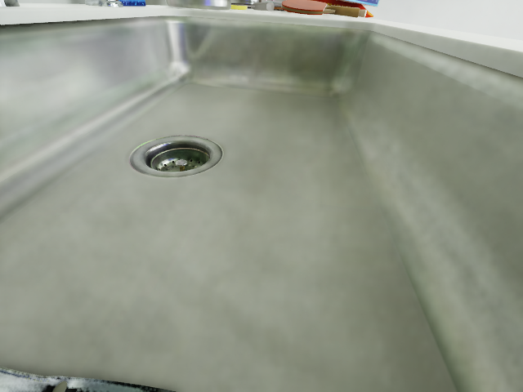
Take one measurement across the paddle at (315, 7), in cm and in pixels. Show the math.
Physical size ≈ 23.5 cm
Edge pixels: (281, 5), (359, 10)
Size in pixels = sqrt((359 - 281)^2 + (10 - 5)^2) = 78 px
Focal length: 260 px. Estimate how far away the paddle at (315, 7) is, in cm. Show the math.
Depth = focal length * physical size / size in pixels = 260 * 23.5 / 78 = 78.3 cm
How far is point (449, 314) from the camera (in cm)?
16.5
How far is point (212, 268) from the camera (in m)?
0.19
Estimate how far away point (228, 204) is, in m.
0.26
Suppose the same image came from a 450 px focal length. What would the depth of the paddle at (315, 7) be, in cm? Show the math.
Depth = focal length * physical size / size in pixels = 450 * 23.5 / 78 = 135.6 cm
